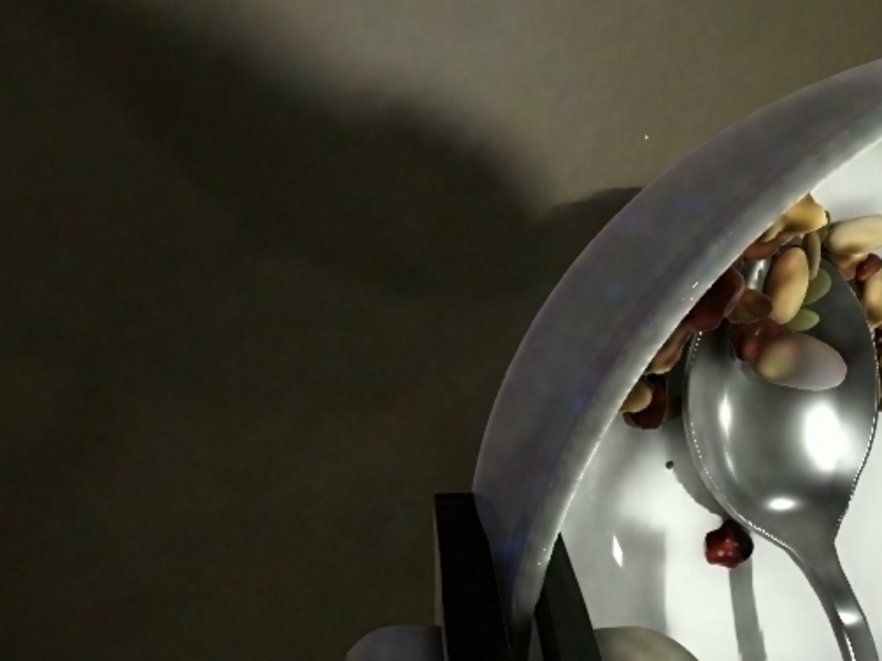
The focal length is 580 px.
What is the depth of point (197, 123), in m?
0.17
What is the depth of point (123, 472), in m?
0.20
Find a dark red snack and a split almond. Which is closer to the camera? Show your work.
Dark red snack: at (732, 551), depth ≈ 13.9 cm
Split almond: at (784, 363), depth ≈ 11.6 cm
Depths: 11.6 < 13.9
Closer to the camera: split almond
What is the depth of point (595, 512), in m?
0.13
